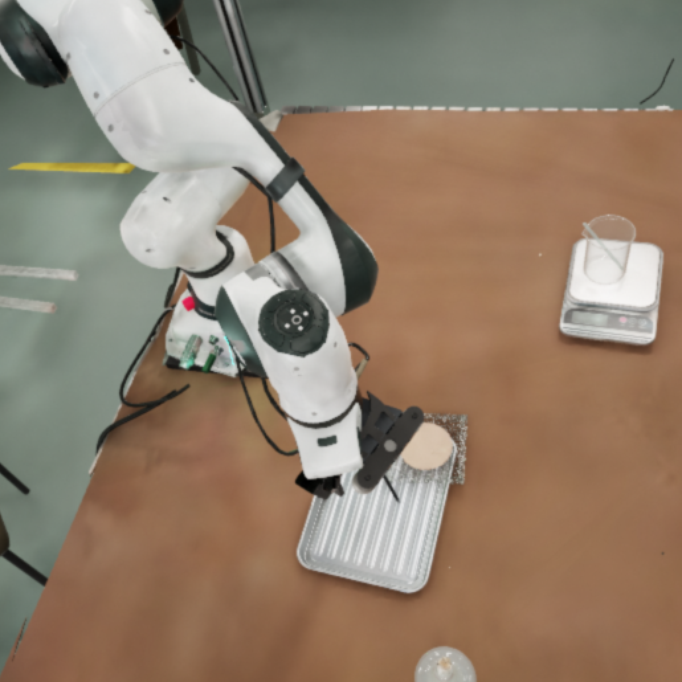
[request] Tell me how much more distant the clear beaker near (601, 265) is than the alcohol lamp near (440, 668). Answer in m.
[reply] 0.33
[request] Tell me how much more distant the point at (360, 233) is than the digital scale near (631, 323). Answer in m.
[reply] 0.26
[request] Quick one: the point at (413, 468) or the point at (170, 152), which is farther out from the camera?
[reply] point at (413, 468)
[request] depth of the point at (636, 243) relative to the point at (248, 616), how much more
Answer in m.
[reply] 0.24
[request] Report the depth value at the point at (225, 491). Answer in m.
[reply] 1.24
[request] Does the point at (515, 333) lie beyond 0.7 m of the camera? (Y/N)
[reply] Y.
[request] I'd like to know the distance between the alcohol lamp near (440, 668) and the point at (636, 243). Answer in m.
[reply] 0.80
